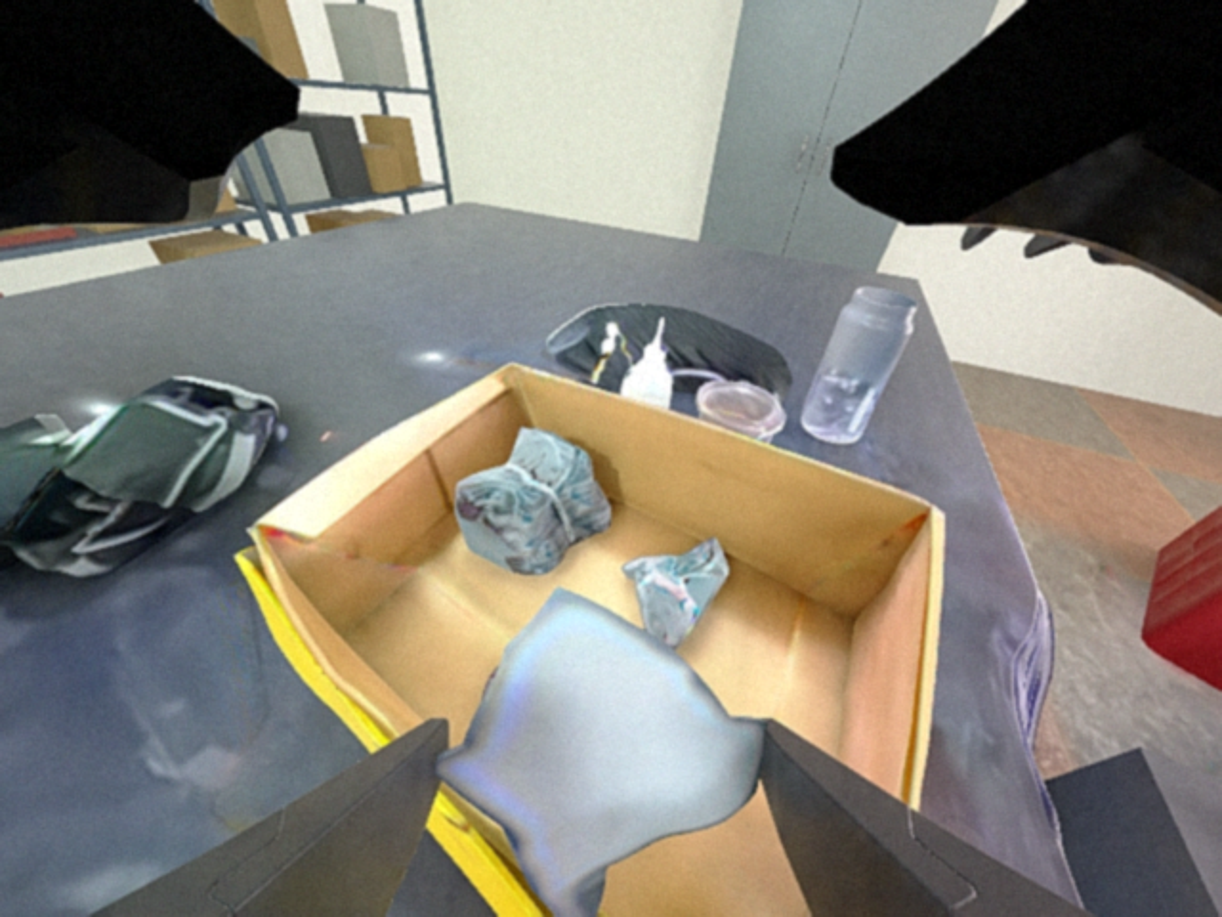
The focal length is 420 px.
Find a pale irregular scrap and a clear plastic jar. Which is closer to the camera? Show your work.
Pale irregular scrap: at (631, 713), depth ≈ 8.6 cm
Clear plastic jar: at (886, 319), depth ≈ 42.0 cm
Comparison: 8.6 < 42.0
Answer: pale irregular scrap
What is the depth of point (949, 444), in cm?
52.3
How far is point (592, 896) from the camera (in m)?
0.096
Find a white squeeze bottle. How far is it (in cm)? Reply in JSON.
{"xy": [650, 386], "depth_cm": 42.0}
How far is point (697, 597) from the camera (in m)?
0.252
